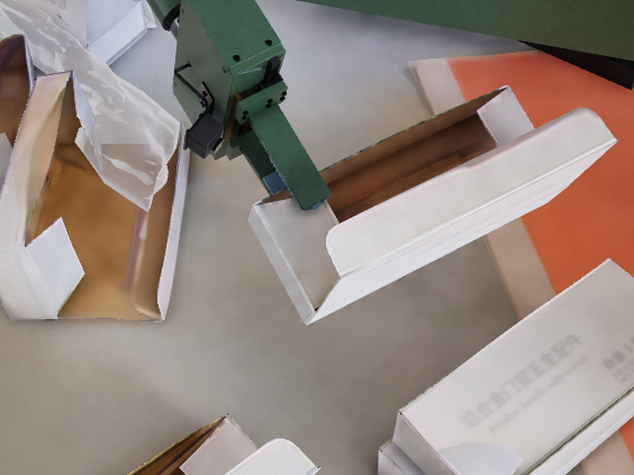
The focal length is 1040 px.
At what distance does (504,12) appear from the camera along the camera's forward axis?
101.0 centimetres

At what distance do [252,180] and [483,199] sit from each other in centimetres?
37.3

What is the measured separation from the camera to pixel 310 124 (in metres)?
1.05

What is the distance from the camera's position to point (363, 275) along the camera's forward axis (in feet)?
2.20

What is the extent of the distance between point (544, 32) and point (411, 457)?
1.548 feet

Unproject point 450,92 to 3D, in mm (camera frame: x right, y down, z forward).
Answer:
(137, -149, 1076)

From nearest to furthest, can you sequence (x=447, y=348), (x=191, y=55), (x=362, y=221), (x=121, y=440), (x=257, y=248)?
(x=362, y=221) < (x=191, y=55) < (x=121, y=440) < (x=447, y=348) < (x=257, y=248)

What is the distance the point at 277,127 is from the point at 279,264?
0.10 metres

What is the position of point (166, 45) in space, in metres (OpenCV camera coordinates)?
(-0.165, -0.212, 1.141)

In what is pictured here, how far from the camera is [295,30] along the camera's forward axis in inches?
45.35

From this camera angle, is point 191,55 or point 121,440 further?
point 121,440

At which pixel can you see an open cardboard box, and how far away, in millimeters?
(499, 157), 679 millimeters

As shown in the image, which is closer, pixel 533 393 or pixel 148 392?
pixel 533 393

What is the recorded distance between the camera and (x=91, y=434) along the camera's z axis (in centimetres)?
81.7

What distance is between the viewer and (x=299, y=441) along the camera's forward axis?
2.653 feet

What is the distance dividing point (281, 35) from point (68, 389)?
1.607 feet

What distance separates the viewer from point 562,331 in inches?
30.05

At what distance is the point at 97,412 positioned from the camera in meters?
0.83
